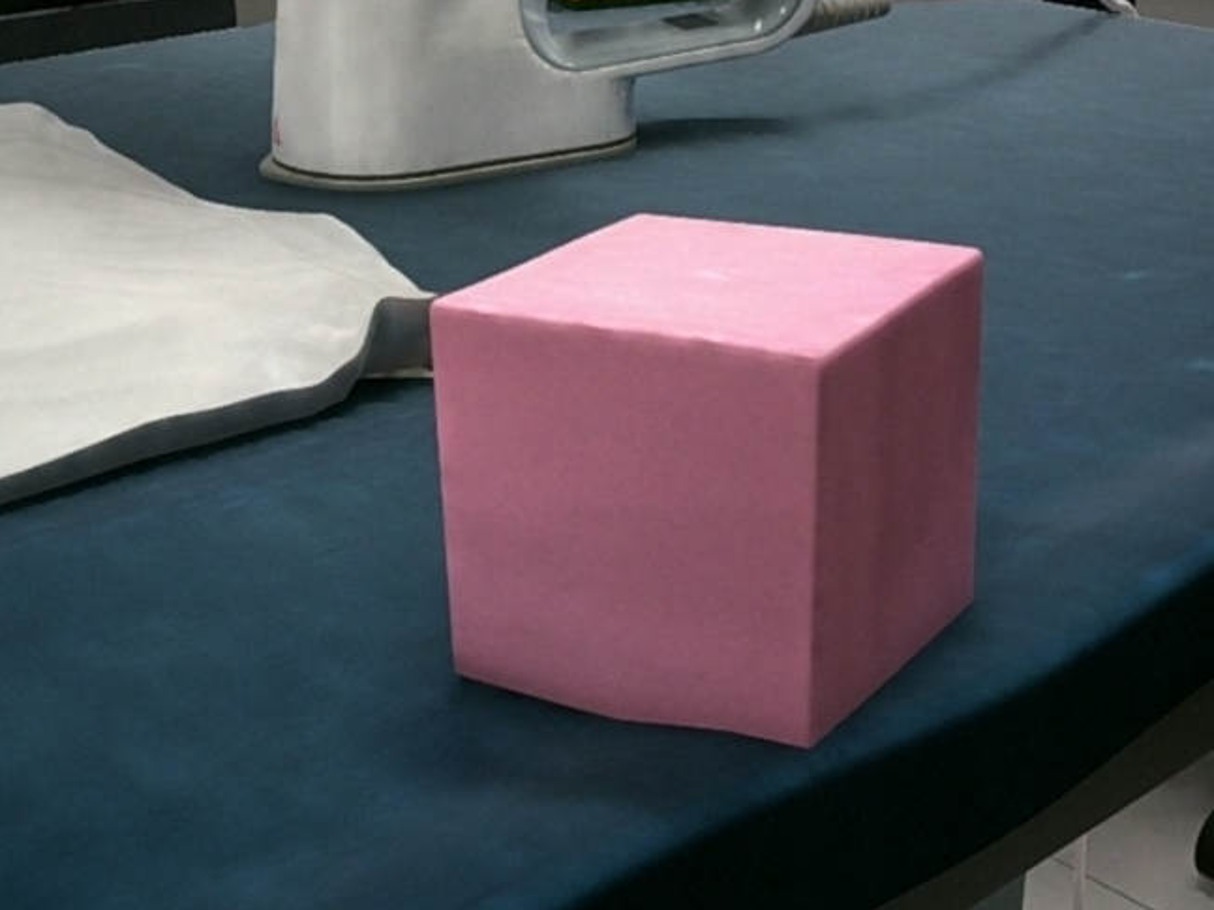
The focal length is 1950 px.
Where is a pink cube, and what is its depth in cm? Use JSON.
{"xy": [815, 398], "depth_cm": 28.8}
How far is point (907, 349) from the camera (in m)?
0.314
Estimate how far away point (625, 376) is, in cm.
30.3
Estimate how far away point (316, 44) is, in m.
0.619
